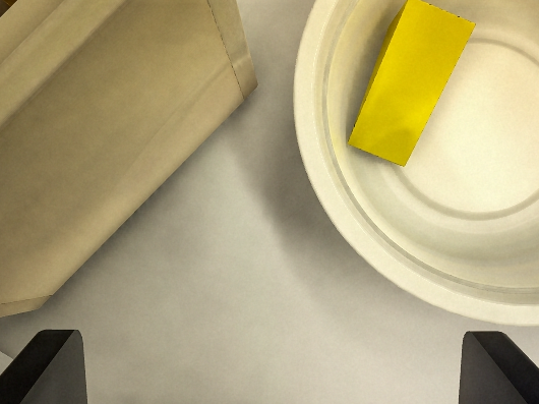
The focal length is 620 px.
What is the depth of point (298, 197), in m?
0.27
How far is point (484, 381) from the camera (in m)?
0.10
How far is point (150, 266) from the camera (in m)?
0.27
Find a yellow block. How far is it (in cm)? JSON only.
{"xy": [413, 78], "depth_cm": 24.9}
